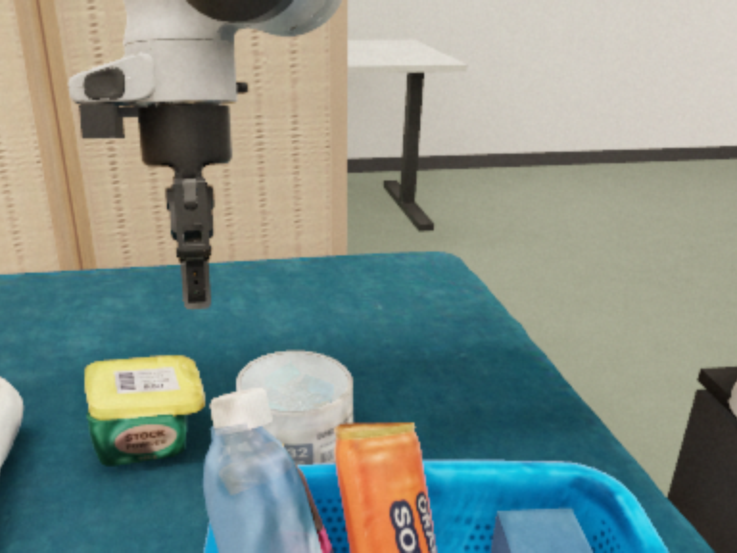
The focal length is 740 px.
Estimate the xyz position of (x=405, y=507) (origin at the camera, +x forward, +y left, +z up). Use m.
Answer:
(0.445, -0.022, -0.138)

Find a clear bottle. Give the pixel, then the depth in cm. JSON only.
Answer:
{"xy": [252, 500], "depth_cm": 38.9}

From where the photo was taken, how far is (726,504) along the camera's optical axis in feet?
2.40

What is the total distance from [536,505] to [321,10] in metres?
0.39

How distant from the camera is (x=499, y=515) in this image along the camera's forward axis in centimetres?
49.2

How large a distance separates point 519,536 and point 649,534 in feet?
0.25

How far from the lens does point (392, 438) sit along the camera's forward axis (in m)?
0.46

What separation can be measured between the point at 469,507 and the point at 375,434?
106 millimetres

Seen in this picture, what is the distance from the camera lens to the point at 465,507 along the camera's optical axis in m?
0.51

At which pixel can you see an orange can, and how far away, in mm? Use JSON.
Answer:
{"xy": [377, 523], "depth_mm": 442}

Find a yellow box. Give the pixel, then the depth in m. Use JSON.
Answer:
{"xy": [127, 419], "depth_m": 0.589}

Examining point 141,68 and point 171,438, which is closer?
point 141,68

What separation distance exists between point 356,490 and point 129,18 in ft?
1.30

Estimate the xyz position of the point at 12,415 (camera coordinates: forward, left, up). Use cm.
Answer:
(59.9, 29.4, -11.5)

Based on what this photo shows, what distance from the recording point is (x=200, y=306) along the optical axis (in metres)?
0.59

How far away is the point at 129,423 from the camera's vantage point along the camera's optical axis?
0.59m

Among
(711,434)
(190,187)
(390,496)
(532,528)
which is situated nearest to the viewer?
(390,496)

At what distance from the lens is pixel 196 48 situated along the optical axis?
1.844 feet

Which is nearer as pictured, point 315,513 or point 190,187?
point 315,513

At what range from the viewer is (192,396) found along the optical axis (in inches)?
24.05
